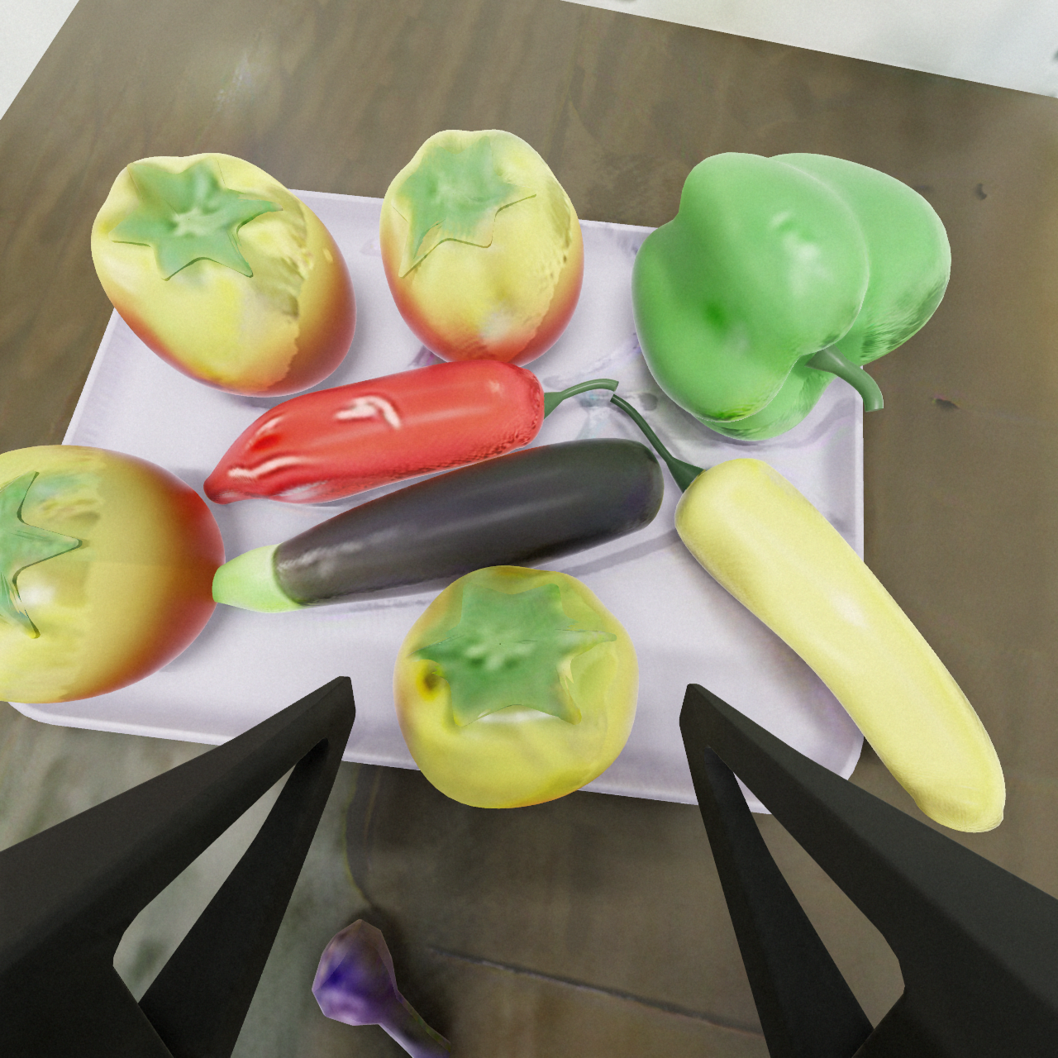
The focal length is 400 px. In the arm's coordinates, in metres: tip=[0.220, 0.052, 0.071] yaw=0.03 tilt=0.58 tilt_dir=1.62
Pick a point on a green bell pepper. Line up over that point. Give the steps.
Green bell pepper: pixel (747, 346)
Spot straight below the gripper: (519, 675)
Offset right in the picture ≈ 0.063 m
Offset up in the picture ≈ 0.101 m
Picture right, in the arm's axes = (cos(yaw), sin(yaw)) = (cos(0.03), sin(0.03)) = (1.000, 0.030)
Picture up, in the arm's axes = (-sin(yaw), cos(yaw)) = (-0.030, 1.000)
Move = offset right × picture right + offset up × picture up = 0.063 × (1.000, 0.030) + 0.101 × (-0.030, 1.000) = (0.060, 0.103) m
Target = tip + move = (0.220, 0.052) + (0.060, 0.103) = (0.280, 0.155) m
Distance to move = √(0.060² + 0.103²) = 0.119 m
Lined up to begin with (within 0.02 m)? 0.119 ≥ 0.02, so no
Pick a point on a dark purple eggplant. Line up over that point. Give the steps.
Dark purple eggplant: pixel (543, 482)
Spot straight below the gripper: (519, 675)
Offset right in the picture ≈ 0.005 m
Offset up in the picture ≈ 0.062 m
Picture right, in the arm's axes = (cos(yaw), sin(yaw)) = (cos(0.03), sin(0.03)) = (1.000, 0.030)
Picture up, in the arm's axes = (-sin(yaw), cos(yaw)) = (-0.030, 1.000)
Move = offset right × picture right + offset up × picture up = 0.005 × (1.000, 0.030) + 0.062 × (-0.030, 1.000) = (0.003, 0.062) m
Target = tip + move = (0.220, 0.052) + (0.003, 0.062) = (0.223, 0.114) m
Distance to move = √(0.003² + 0.062²) = 0.062 m
Lined up to begin with (within 0.02 m)? 0.062 ≥ 0.02, so no
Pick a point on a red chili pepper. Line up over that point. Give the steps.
Red chili pepper: pixel (365, 423)
Spot straight below the gripper: (519, 675)
Offset right in the picture ≈ -0.053 m
Offset up in the picture ≈ 0.081 m
Picture right, in the arm's axes = (cos(yaw), sin(yaw)) = (cos(0.03), sin(0.03)) = (1.000, 0.030)
Picture up, in the arm's axes = (-sin(yaw), cos(yaw)) = (-0.030, 1.000)
Move = offset right × picture right + offset up × picture up = -0.053 × (1.000, 0.030) + 0.081 × (-0.030, 1.000) = (-0.055, 0.079) m
Target = tip + move = (0.220, 0.052) + (-0.055, 0.079) = (0.165, 0.131) m
Distance to move = √((-0.055)² + 0.079²) = 0.096 m
Lined up to begin with (within 0.02 m)? 0.096 ≥ 0.02, so no
